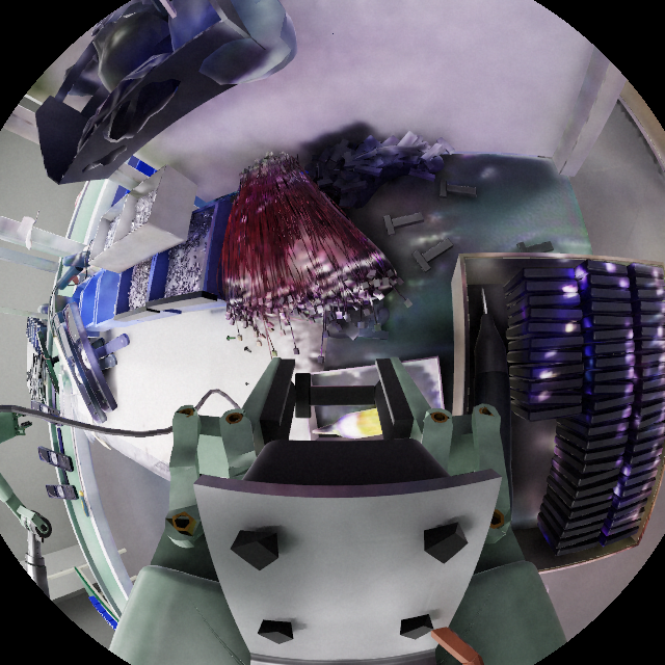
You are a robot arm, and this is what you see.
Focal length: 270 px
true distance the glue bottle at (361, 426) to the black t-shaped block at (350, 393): 113 mm.
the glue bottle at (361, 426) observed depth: 237 mm.
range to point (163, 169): 251 mm.
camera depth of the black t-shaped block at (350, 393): 140 mm.
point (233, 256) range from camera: 273 mm.
